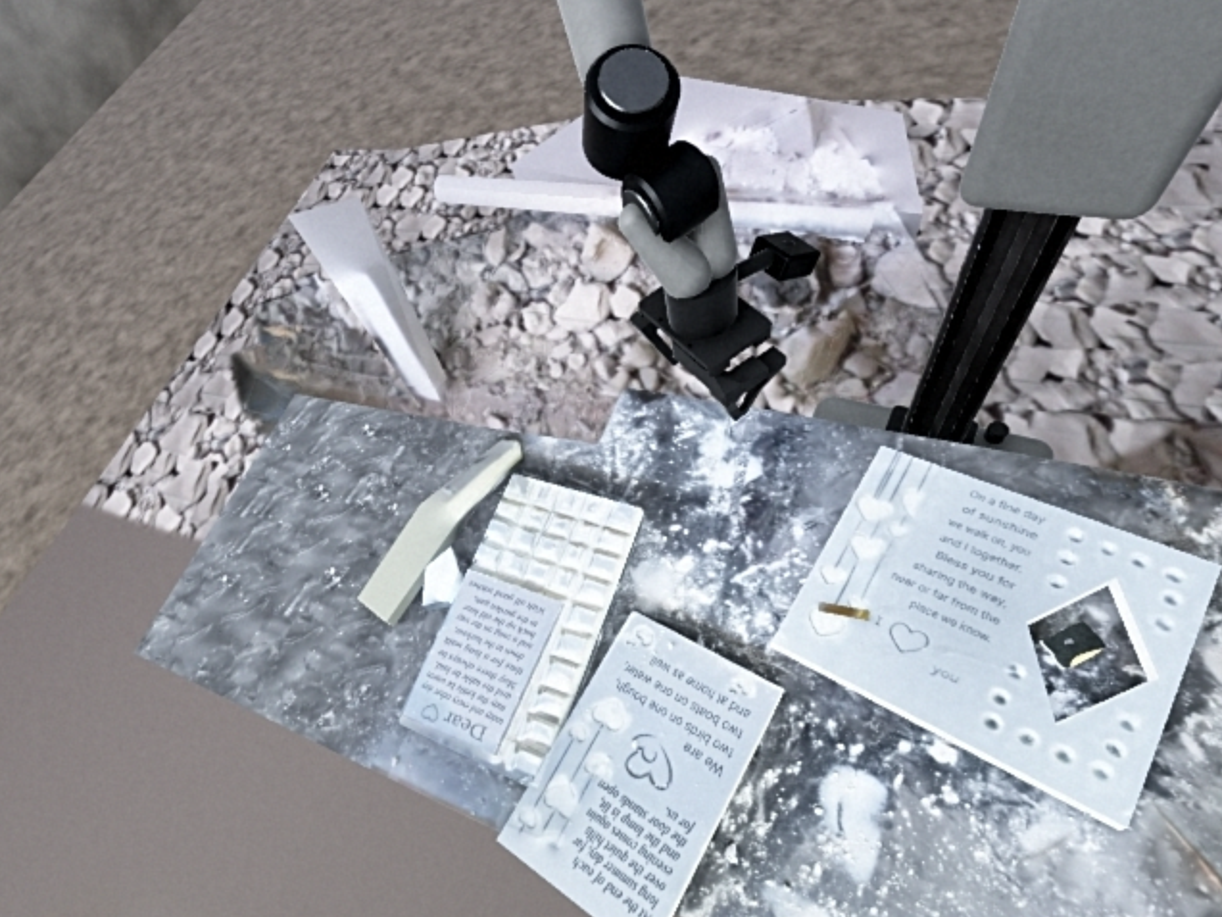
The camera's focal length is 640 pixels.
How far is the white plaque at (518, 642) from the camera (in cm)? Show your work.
Real span ≈ 29.8 cm
Edge pixels: (466, 755), (588, 494)
Span in the image = √((588 - 466)² + (755 - 494)²) = 288 px
Depth = focal length × real span / span in the image = 640 × 29.8 / 288 = 66.2 cm
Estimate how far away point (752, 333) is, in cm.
51.4
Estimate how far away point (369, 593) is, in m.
0.729
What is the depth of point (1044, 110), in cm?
57.1
